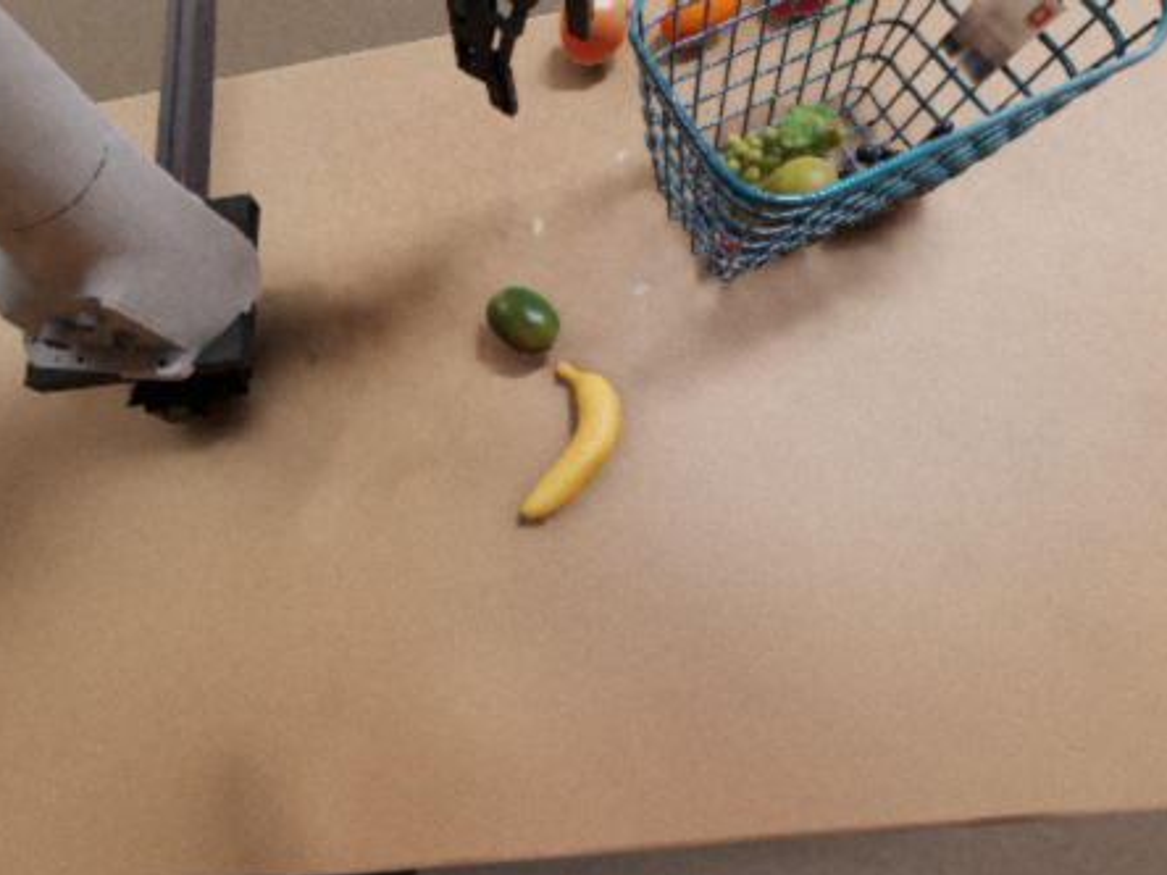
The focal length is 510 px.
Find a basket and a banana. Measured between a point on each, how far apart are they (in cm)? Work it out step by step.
Basket: pixel (984, 27), depth ≈ 43.9 cm
Banana: pixel (584, 466), depth ≈ 45.9 cm
Gap in the image plane ≈ 51.1 cm
Depth gap = 45.9 − 43.9 = 2.0 cm
Total distance = √(gap in the image plane² + depth gap²) = √(51.1² + 2.0²) = 51.1 cm
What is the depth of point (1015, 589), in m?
0.430
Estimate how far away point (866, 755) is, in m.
0.413
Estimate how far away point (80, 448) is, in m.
0.554
